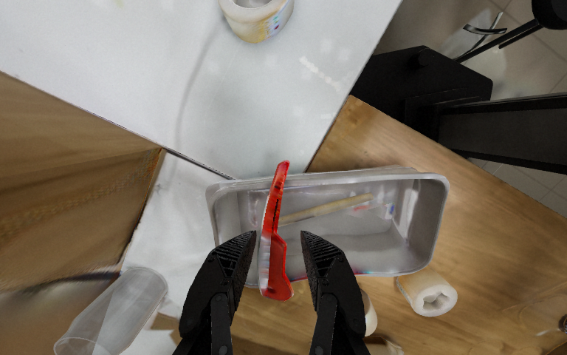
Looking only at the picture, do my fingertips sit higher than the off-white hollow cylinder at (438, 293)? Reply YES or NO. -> YES
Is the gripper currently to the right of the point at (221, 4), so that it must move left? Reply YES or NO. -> YES
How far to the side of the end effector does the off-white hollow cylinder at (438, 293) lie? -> 0.255 meters right
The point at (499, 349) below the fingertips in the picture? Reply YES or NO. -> YES
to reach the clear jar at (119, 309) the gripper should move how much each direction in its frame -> 0.212 meters left, then 0.124 meters down, then 0.013 meters forward
